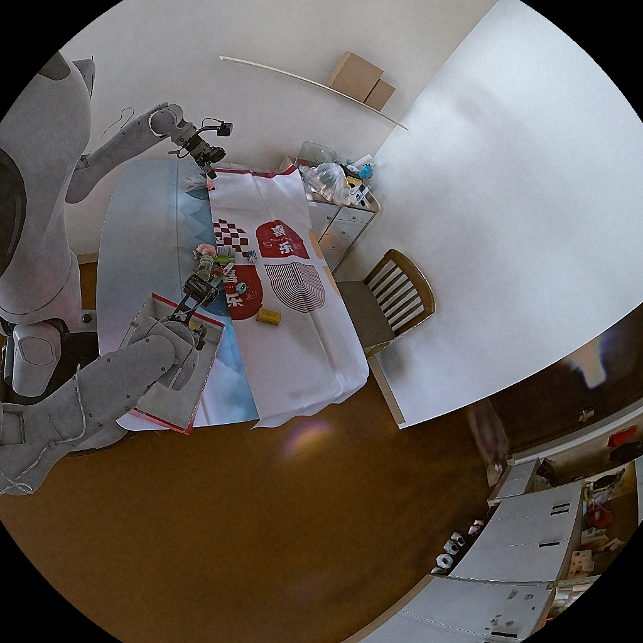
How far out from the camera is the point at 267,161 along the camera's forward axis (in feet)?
4.204

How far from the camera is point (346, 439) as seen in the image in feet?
4.828

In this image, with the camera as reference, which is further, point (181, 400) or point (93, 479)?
point (93, 479)

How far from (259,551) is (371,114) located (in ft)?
8.079

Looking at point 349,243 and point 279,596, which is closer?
point 279,596

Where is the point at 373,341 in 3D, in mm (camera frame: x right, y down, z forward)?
(281, 107, 1393)

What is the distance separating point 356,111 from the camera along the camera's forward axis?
1.142m

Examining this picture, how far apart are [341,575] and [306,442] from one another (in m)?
0.874

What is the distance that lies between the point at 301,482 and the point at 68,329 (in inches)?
49.99

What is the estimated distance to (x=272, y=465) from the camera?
1205mm

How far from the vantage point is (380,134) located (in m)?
1.342

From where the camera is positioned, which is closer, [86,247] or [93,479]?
[93,479]

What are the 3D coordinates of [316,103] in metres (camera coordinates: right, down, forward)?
(-0.025, -1.146, 1.031)

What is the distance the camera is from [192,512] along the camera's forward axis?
2.928 ft

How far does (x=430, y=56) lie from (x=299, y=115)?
88.8 cm

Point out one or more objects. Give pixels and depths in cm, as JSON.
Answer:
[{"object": "printed tablecloth", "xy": [313, 318], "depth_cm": 85.6}, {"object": "chair", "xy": [372, 327], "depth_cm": 144.6}]

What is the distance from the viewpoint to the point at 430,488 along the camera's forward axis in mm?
1517

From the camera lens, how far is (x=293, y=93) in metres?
0.940
